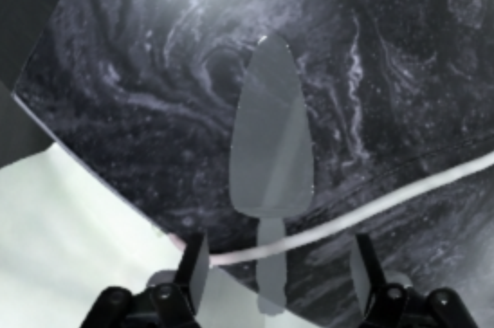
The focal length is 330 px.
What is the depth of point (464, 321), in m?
0.09
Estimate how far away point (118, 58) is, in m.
0.20
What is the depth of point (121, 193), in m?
0.23
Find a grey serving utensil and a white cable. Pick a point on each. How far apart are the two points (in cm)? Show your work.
Grey serving utensil: at (265, 159), depth ≈ 21.3 cm
White cable: at (392, 197), depth ≈ 19.3 cm
Gap in the image plane ≈ 8.3 cm
Depth gap = 21.3 − 19.3 = 2.0 cm
Total distance = √(gap in the image plane² + depth gap²) = √(8.3² + 2.0²) = 8.5 cm
